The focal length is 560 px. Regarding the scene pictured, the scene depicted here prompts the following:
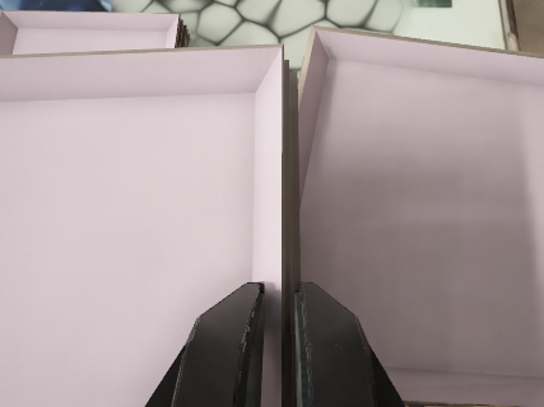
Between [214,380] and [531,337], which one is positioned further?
[531,337]

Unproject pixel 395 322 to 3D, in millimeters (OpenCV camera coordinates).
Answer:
(34, 32, 152)

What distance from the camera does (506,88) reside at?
18.1 cm

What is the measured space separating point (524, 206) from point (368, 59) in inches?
2.69

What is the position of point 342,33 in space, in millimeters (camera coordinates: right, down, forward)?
(23, -55, 183)

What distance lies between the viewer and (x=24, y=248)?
0.378ft

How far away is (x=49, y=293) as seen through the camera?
111mm

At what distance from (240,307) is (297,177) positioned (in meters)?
0.04

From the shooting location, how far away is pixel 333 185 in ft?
0.56

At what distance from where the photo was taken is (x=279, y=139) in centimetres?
11.0

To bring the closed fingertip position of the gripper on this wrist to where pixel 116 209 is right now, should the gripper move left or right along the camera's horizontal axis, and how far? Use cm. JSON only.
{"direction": "left", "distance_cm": 3.3}

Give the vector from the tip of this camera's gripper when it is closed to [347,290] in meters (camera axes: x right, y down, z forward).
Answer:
(0.019, 0.008, 0.054)

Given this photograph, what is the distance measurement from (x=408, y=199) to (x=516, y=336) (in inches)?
1.89

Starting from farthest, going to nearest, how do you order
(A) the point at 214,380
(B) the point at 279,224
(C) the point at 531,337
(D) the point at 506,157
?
(D) the point at 506,157, (C) the point at 531,337, (B) the point at 279,224, (A) the point at 214,380

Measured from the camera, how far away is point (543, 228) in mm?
161

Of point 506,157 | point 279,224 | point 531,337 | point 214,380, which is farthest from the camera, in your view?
point 506,157

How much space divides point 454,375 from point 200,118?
9.2 cm

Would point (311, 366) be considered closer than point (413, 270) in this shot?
Yes

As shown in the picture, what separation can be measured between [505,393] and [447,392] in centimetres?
1.4

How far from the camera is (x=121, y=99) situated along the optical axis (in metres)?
0.12

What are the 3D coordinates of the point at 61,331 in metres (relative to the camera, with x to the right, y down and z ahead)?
(-0.040, 0.024, 0.109)

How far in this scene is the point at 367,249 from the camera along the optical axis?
0.16 m

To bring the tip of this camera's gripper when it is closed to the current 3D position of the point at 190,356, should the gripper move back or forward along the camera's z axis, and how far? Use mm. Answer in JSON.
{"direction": "back", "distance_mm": 33}

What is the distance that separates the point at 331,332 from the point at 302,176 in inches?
3.83

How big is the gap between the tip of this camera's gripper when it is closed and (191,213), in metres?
0.03

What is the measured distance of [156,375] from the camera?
104mm

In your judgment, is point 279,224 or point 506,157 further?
point 506,157
